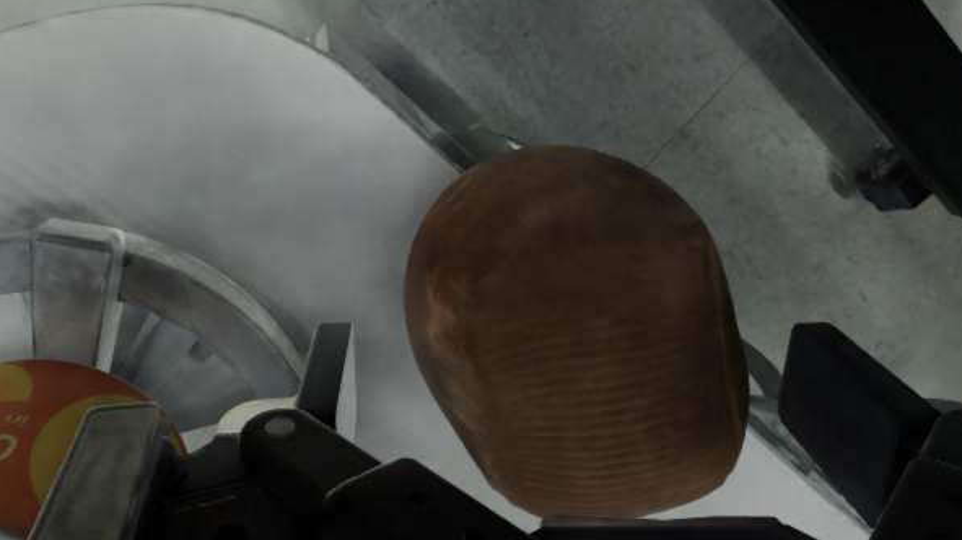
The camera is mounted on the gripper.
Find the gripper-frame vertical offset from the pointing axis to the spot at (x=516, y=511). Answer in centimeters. down by 7.5 cm
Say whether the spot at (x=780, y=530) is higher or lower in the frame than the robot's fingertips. lower
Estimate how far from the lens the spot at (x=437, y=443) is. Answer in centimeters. 22.3 cm
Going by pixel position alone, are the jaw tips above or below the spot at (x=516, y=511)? above
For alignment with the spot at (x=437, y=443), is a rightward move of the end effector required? no
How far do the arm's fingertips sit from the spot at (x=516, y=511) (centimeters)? 8.5 cm
